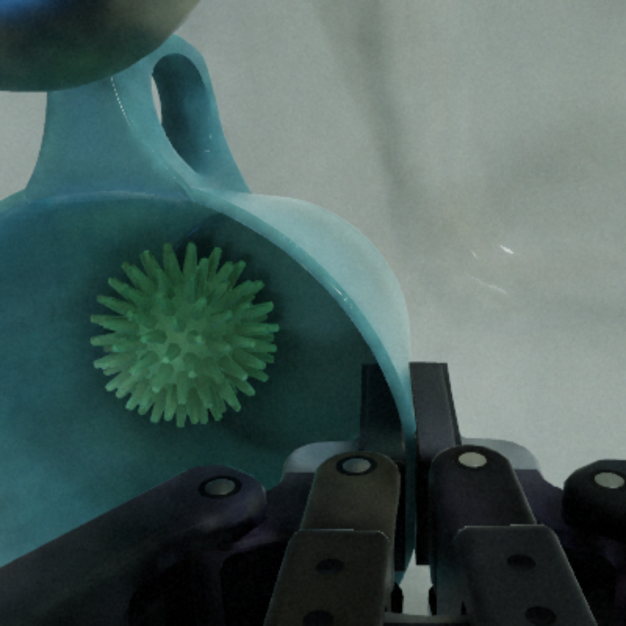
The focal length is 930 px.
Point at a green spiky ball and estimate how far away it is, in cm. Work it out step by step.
Position in the image: (196, 340)
Edge pixels: (98, 334), (273, 334)
Size in the image = 273 - 98 = 175 px
Physical size: about 3.8 cm
Distance = focal length * physical size / size in the image = 930 * 3.8 / 175 = 20.2 cm
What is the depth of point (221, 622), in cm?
12.7
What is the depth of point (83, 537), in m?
0.114
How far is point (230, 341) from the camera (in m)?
0.193
